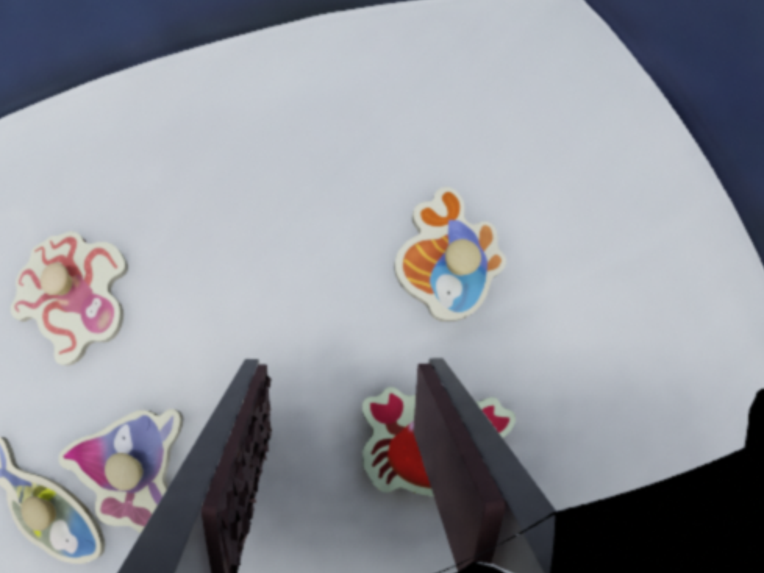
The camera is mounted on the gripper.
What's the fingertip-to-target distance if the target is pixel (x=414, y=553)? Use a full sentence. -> Distance from the claw tips to pixel (x=414, y=553) is estimated at 0.079 m.
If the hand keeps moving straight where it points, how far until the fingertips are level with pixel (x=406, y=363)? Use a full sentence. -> Ignoring sideways offset, pixel (x=406, y=363) is ahead of the fingertips along the tool axis by 0.052 m.
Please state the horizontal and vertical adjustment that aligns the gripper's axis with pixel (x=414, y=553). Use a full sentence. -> The alignment correction needed for pixel (x=414, y=553) in the gripper's frame is 0.026 m right and 0.072 m down.
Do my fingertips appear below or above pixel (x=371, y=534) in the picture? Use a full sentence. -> In the picture, the fingertips are above pixel (x=371, y=534).
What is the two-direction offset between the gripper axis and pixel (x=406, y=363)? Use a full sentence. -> The sideways and vertical offset from the gripper's axis to pixel (x=406, y=363) is 0.024 m right and 0.012 m down.
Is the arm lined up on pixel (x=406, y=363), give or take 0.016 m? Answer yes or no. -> no
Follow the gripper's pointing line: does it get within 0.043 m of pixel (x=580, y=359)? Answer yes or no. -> no
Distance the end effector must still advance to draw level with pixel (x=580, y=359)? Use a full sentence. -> The approach depth from the fingertips to pixel (x=580, y=359) is about 0.049 m.
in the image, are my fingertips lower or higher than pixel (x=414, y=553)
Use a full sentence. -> In the image, the fingertips appear higher than pixel (x=414, y=553).
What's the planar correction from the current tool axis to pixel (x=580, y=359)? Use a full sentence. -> To line the gripper up with pixel (x=580, y=359) in its own frame, it should move 0.093 m right and 0.015 m down.
